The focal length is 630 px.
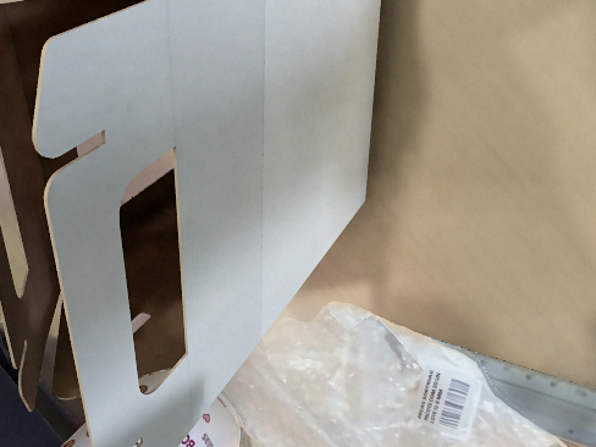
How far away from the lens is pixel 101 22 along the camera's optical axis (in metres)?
0.097

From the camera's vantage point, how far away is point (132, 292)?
224 mm

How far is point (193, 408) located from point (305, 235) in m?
0.075

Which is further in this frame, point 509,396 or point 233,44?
point 509,396

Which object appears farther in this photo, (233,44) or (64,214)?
(233,44)

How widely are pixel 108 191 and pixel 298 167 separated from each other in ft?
0.309

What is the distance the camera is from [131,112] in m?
0.110

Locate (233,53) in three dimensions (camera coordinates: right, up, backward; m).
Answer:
(-0.014, 0.037, -0.139)

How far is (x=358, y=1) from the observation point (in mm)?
214

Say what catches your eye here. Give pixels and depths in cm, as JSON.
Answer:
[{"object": "bubble wrap sheet", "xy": [302, 376], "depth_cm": 33.1}]

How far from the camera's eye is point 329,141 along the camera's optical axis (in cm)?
21.8

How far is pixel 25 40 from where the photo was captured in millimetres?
193

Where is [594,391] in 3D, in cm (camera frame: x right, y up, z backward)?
(12.7, -7.2, -27.5)

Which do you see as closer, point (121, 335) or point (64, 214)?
point (64, 214)

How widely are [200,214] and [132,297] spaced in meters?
0.090

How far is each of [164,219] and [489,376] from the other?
0.164 m

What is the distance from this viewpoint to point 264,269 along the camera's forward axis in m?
0.191

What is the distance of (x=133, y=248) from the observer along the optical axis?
24.8cm
